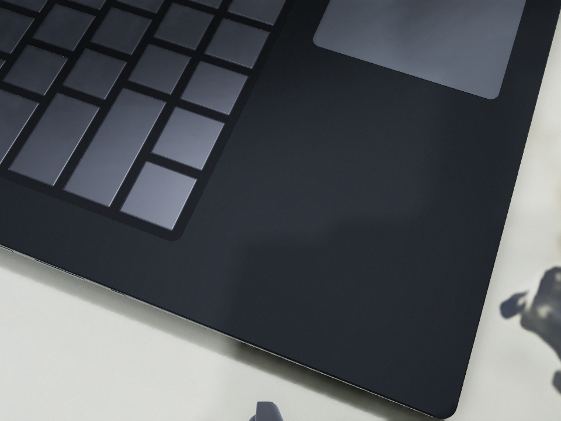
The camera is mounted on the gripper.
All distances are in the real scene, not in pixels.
Input: How far is the spot at <433, 165> from the spot at <401, 241>?
Output: Somewhere around 0.026 m.
Input: At what distance from the camera does the spot at <24, 55> appear?
Output: The depth is 0.196 m.
Input: What's the distance to the spot at <142, 101> from the camera position?
Output: Looks like 0.190 m.
Input: What depth does the camera see the spot at <401, 241> at?
Output: The spot at <401, 241> sits about 0.173 m away.
